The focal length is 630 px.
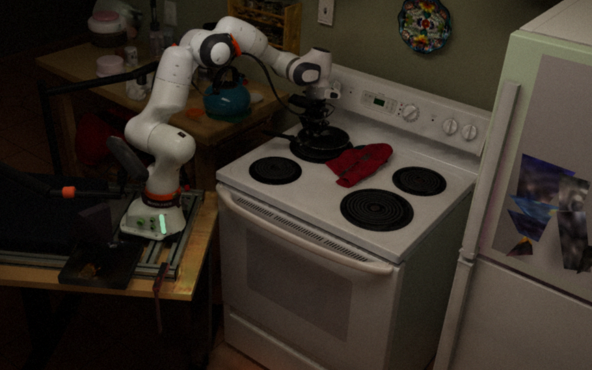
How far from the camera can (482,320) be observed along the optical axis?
1.682 m

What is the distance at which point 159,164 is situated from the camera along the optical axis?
6.562ft

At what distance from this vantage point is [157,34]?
3.019 meters

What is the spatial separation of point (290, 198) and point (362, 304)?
0.430 m

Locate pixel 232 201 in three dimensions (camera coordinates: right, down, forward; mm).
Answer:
(-226, 58, 2258)

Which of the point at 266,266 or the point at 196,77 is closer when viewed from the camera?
the point at 266,266

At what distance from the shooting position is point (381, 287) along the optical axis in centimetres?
202.4

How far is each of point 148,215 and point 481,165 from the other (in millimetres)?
1132

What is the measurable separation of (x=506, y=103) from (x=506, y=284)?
481 millimetres

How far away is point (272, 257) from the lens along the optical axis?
2.305 meters

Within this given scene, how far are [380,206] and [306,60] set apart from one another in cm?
57.4

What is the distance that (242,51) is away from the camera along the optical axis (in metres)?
2.058

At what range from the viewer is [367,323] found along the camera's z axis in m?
2.139

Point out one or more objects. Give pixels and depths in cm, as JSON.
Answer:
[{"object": "red cloth", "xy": [383, 154], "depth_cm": 237.9}, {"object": "oven door", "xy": [325, 294], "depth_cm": 221.0}, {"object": "blue kettle", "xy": [229, 105], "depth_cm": 259.0}]

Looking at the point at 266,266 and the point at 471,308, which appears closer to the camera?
the point at 471,308

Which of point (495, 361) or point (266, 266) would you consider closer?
point (495, 361)

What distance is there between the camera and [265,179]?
2319 millimetres

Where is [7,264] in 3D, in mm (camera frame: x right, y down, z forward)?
(-930, 256, 2041)
